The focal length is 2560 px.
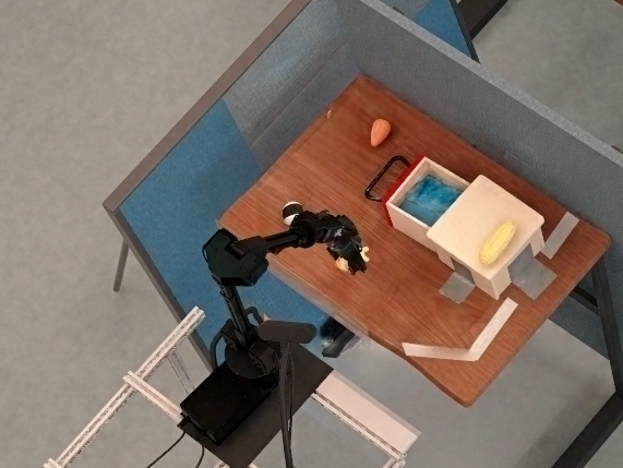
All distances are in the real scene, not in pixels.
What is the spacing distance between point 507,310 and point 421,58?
1.536 feet

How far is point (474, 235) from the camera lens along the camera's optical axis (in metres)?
4.45

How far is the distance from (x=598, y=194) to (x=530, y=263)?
0.20 meters

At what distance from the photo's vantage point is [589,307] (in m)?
4.81

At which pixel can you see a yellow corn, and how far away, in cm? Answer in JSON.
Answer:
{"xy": [486, 253], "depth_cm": 439.6}

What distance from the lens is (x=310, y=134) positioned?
473.7 cm

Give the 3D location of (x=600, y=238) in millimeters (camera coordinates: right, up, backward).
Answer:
(511, -8, -4520)

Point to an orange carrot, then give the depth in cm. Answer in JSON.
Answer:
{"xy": [383, 129], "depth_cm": 467.9}

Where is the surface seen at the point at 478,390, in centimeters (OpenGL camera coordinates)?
(28.9, -27.0, -442.7)

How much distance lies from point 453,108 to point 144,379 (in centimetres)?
73.5

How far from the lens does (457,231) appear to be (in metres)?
4.46

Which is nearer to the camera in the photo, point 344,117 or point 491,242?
point 491,242

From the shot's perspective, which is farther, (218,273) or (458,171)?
(458,171)

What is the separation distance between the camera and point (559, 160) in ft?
14.49

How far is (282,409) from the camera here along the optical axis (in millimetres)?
4134

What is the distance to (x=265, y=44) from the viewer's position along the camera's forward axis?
4752mm

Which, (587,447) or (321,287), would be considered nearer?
(321,287)

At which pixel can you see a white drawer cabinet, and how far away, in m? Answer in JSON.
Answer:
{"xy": [463, 234], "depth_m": 4.459}

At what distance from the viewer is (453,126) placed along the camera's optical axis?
465.9 centimetres

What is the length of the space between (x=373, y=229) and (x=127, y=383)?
1.713 feet
